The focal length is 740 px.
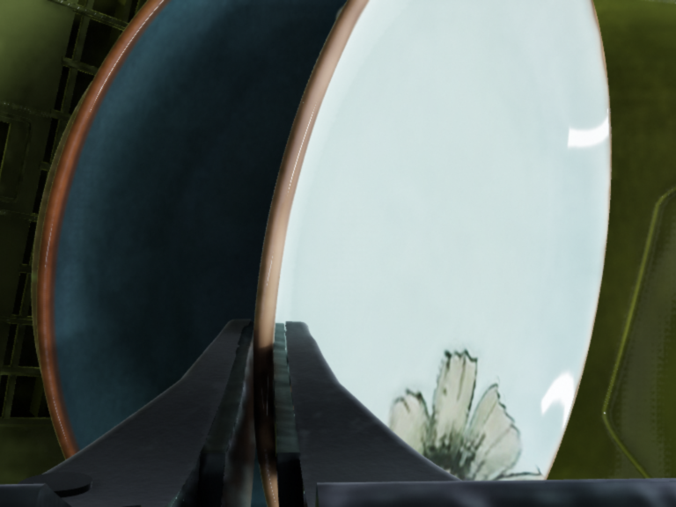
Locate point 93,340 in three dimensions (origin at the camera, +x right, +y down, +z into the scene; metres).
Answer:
(-0.059, 0.021, 0.179)

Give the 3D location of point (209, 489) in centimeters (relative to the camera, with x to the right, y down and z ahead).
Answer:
(-1.4, 2.6, 8.1)

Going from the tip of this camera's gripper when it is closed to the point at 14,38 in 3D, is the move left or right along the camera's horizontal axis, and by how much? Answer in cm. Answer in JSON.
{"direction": "left", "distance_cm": 7.9}

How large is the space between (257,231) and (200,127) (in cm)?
3.8

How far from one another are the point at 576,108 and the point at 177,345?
0.529 feet

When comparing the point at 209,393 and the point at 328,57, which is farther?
the point at 328,57

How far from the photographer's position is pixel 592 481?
0.03 meters

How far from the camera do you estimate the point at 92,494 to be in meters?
0.07

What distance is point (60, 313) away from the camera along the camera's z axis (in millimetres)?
166

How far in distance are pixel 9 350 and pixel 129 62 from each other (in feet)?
0.40

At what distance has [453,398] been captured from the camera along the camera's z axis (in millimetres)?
241

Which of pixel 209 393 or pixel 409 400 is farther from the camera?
pixel 409 400

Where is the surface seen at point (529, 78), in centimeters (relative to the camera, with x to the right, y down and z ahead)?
(6.3, -5.7, 24.6)

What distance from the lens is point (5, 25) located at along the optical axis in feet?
0.68

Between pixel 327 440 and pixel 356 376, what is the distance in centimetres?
10.4

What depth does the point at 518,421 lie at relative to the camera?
27.4cm

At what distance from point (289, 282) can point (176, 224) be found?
0.06 m

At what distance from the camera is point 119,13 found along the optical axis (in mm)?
240

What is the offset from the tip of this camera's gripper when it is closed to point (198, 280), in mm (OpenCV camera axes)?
(-26, -4, 70)

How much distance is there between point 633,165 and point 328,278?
24.3 cm

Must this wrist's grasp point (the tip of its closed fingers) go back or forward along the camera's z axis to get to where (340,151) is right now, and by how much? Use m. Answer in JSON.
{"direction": "forward", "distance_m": 0.028}

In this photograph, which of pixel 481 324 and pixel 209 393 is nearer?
pixel 209 393

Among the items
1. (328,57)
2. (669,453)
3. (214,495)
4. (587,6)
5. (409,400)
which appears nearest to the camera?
(214,495)

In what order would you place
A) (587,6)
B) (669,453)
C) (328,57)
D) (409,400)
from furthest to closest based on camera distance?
1. (669,453)
2. (587,6)
3. (409,400)
4. (328,57)

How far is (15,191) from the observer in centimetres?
21.7

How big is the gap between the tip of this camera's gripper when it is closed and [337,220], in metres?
0.04

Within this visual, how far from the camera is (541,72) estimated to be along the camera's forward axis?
0.817ft
